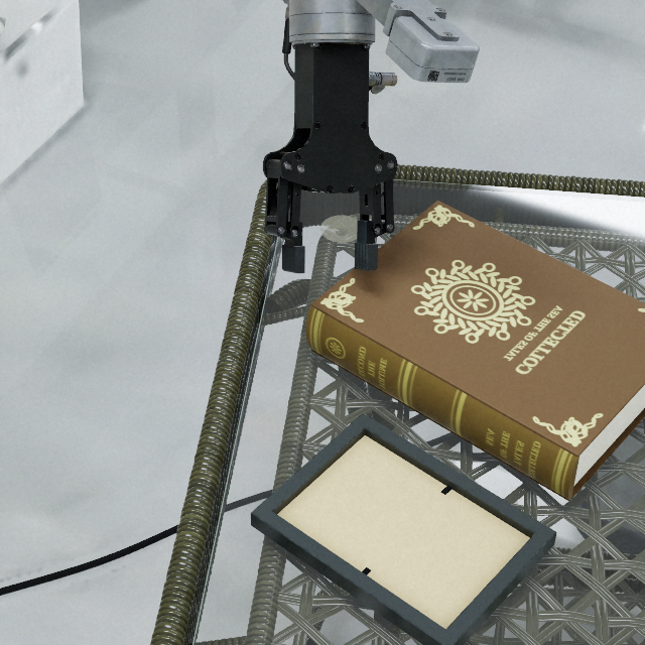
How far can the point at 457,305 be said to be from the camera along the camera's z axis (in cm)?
99.7

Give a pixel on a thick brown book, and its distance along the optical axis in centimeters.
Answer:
(525, 399), 93.3 centimeters

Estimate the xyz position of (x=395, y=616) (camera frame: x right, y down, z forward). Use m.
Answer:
(0.043, 0.174, 0.855)

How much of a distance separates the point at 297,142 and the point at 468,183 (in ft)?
0.83

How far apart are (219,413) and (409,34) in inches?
11.76

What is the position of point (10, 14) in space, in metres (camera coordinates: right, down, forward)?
(-0.506, -0.499, 2.342)

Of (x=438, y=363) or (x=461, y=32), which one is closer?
(x=461, y=32)

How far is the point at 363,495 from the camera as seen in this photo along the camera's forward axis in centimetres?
92.4

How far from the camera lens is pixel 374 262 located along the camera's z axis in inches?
38.64

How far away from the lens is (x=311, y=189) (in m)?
0.97

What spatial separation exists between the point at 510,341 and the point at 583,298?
0.07 metres

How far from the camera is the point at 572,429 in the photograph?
91.4cm

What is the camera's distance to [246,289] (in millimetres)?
1077

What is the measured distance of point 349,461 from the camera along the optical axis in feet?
3.10

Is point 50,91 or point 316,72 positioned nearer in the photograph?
point 316,72

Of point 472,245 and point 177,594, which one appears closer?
point 177,594

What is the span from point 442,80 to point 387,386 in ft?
0.77

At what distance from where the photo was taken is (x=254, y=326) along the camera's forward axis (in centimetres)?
107.4
